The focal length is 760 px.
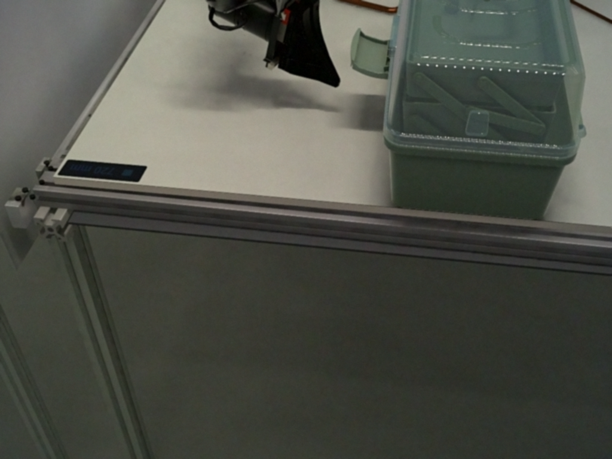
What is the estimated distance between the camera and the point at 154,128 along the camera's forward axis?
3.515 ft

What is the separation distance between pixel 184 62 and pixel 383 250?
0.482 metres

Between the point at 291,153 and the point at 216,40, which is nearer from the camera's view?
the point at 291,153

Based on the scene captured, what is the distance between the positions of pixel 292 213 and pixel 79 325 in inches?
16.92

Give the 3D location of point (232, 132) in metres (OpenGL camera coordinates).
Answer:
(-0.102, 0.136, -1.062)

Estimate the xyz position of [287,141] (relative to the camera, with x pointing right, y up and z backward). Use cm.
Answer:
(-2.6, 12.0, -104.4)

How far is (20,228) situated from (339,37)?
591 mm

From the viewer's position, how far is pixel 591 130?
1.054 meters

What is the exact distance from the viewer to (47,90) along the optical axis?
1.095 meters

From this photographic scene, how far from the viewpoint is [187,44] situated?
124.6 centimetres

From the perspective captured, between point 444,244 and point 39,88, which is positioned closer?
point 444,244

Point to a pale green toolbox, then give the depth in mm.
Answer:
(470, 80), 796 mm

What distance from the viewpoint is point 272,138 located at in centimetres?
105.1

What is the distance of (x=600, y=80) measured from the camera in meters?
1.147

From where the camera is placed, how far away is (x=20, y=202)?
3.235 ft

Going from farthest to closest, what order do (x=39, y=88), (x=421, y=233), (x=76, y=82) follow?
(x=76, y=82)
(x=39, y=88)
(x=421, y=233)

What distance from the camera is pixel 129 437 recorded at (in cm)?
138.4

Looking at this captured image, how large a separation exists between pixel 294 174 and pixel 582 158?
15.03 inches
